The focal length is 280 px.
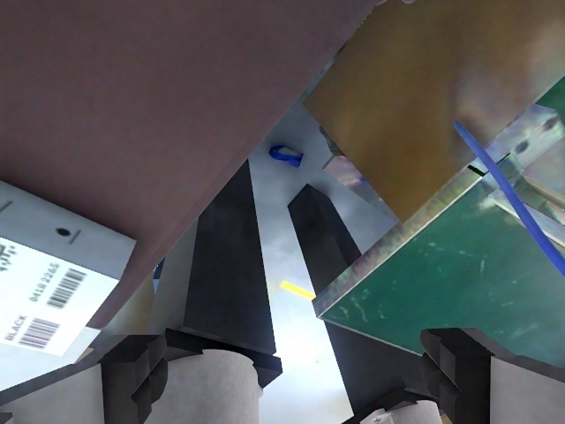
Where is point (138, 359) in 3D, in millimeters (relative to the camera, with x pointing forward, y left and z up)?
(69, 36, -37)

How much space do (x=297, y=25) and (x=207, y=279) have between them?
13.79 inches

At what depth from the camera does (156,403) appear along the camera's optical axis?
0.959 ft

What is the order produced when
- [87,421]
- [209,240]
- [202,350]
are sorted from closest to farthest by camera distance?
1. [87,421]
2. [202,350]
3. [209,240]

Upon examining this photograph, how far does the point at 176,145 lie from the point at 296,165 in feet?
3.15

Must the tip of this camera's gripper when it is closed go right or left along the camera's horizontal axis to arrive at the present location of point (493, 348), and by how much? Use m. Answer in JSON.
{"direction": "right", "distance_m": 0.049}

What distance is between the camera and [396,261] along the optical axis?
1.035 ft

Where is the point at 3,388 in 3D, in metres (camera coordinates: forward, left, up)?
(0.240, 0.241, -0.152)

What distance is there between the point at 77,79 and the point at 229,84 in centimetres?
6.8

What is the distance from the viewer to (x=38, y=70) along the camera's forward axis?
12.1cm

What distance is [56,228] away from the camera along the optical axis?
14.5cm

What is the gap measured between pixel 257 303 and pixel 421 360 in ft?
1.22

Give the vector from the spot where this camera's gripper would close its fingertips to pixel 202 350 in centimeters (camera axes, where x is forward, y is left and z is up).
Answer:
(24.2, 9.7, -12.0)

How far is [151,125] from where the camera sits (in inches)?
5.55

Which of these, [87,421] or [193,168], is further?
[193,168]

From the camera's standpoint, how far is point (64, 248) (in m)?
0.14

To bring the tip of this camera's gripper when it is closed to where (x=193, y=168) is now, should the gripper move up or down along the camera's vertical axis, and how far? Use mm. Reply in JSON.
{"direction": "up", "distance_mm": 68}

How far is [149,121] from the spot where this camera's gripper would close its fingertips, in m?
0.12

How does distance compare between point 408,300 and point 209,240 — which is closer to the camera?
point 408,300

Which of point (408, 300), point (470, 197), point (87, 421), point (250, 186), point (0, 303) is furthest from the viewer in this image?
point (250, 186)

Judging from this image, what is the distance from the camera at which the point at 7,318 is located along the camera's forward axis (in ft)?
0.49

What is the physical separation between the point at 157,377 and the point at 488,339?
0.299 feet

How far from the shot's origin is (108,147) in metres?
0.14

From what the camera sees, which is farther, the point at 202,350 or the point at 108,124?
the point at 202,350

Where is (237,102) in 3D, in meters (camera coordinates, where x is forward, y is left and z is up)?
(0.141, 0.023, 0.056)

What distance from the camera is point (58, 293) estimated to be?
0.481ft

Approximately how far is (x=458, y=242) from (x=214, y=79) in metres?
0.31
